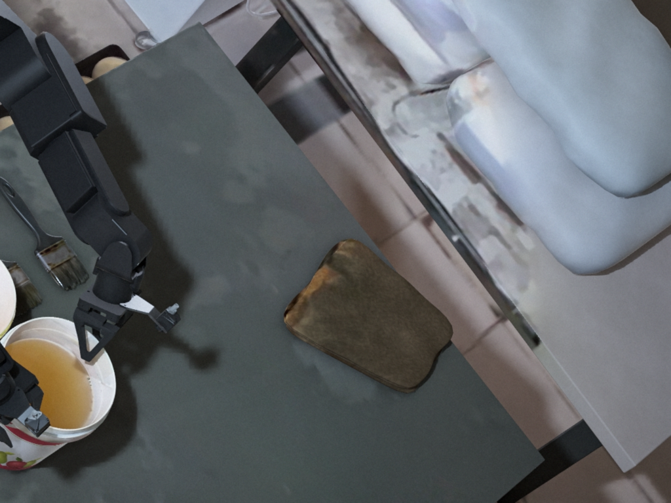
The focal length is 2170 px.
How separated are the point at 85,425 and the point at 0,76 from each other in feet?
1.706

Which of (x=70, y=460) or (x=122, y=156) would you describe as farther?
(x=122, y=156)

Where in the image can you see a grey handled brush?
[58, 268]

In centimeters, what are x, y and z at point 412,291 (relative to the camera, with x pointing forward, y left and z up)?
(373.4, -13.2, -6.9)

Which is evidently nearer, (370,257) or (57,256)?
(57,256)

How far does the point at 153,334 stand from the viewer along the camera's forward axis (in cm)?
344.1

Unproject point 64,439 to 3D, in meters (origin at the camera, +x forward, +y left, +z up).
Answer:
(3.069, 0.383, -0.265)

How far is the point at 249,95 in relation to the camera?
3.786 m

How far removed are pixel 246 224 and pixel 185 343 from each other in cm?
27.8

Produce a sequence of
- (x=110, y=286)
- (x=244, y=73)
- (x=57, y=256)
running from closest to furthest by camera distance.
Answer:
1. (x=110, y=286)
2. (x=57, y=256)
3. (x=244, y=73)

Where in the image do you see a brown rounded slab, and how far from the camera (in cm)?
[400, 339], 367.1 cm

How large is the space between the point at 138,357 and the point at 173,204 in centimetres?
30.6

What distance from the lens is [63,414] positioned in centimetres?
313.0

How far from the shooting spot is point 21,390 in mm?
2968

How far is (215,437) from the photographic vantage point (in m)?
3.409

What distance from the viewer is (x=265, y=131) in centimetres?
376.5

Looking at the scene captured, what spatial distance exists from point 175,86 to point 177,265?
0.352 meters

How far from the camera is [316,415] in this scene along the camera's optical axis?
3533 mm

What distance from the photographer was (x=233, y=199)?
143.93 inches
